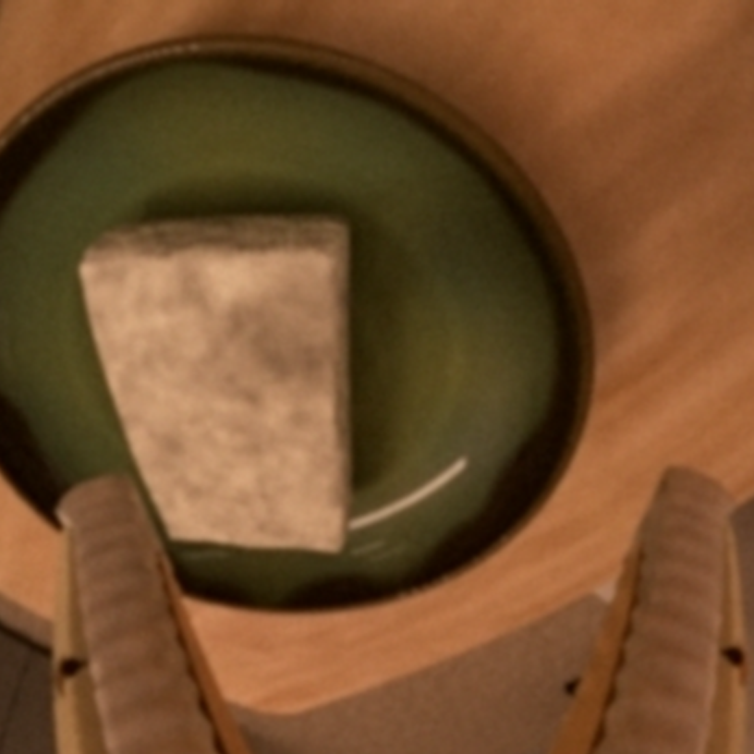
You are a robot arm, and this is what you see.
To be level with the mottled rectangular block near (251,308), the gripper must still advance 3.6 cm.
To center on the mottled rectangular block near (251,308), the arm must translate left.
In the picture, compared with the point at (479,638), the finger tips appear higher.
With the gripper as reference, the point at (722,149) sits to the right.
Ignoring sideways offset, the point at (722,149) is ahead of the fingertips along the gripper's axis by 8.2 cm.
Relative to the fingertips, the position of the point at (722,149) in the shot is higher.
